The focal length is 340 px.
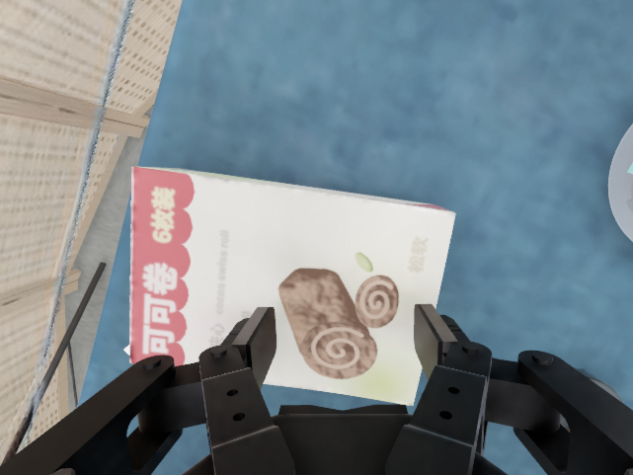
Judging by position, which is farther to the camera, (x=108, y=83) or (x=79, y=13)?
(x=108, y=83)

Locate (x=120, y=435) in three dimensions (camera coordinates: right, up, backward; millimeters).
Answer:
(-47, -48, -84)

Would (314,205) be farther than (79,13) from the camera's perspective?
No

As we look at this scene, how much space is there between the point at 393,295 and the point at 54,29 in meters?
0.69

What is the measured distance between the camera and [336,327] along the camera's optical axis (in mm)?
167

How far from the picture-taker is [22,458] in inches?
2.80

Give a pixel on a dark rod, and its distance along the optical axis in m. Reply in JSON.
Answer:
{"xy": [17, 441], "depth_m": 0.792}

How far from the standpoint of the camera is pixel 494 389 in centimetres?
9.5

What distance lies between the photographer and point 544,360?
91 millimetres

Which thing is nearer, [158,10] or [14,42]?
[14,42]

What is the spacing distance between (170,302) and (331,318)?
0.08 m

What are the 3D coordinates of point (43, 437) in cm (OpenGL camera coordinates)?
(-5.9, -4.4, -7.6)

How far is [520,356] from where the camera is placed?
9.6 centimetres

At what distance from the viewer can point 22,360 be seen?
2.984 ft

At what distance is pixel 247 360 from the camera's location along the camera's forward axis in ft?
0.38

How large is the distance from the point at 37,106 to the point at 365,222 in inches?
29.71

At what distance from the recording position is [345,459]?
6.6 cm

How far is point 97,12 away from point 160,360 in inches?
27.28
